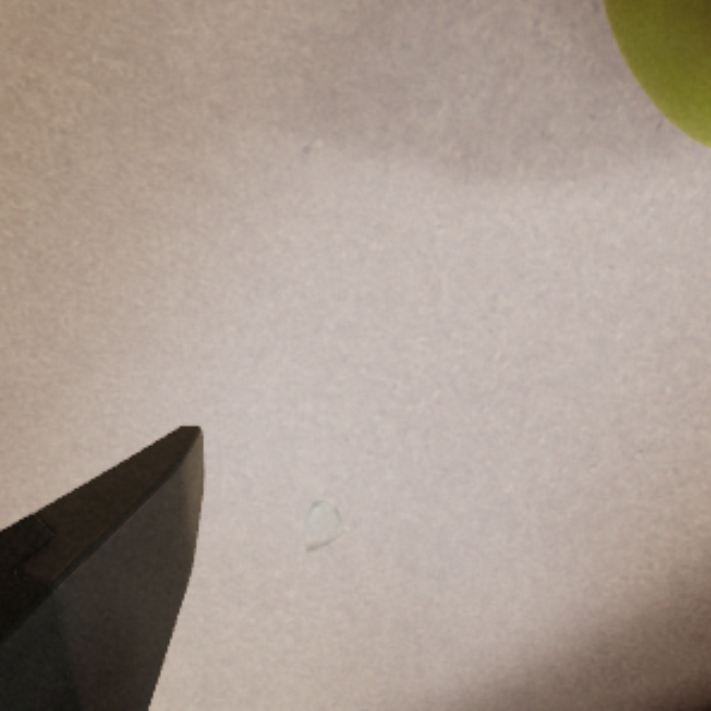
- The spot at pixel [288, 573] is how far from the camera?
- 374 mm.
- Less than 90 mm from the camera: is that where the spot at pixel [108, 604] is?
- Nope.
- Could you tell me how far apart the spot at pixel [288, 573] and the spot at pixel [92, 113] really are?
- 147 mm.
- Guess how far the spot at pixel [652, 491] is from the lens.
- 352 mm.
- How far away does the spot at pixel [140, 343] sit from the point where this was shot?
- 334 mm.
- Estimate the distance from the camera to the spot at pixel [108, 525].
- 128 mm.
